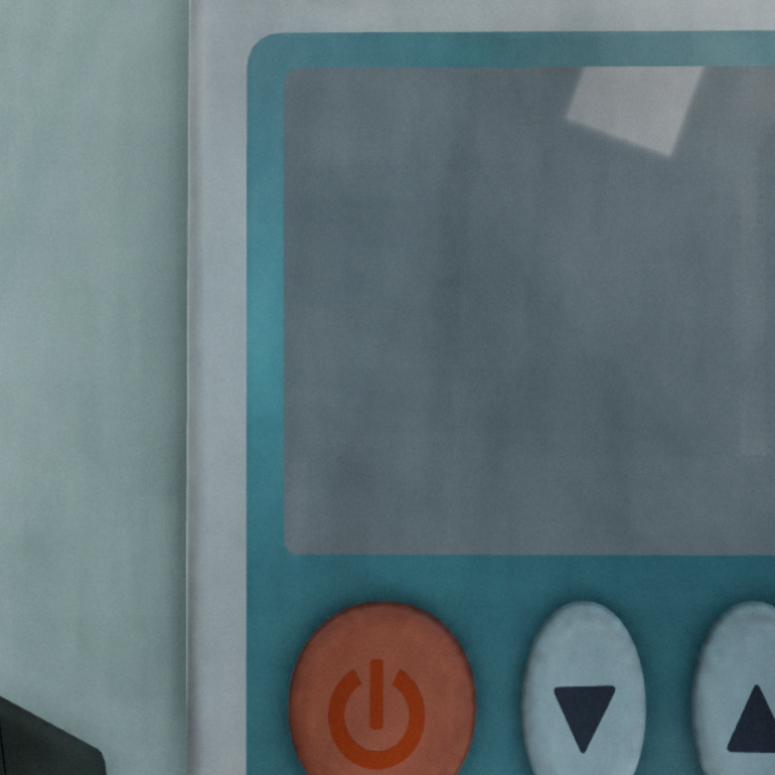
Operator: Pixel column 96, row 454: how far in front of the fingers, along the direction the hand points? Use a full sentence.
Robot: The axial distance from the jaws to pixel column 96, row 454 is 2cm.
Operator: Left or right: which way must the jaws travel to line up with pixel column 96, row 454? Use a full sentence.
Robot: In this image, pixel column 96, row 454 sits on the gripper's left.
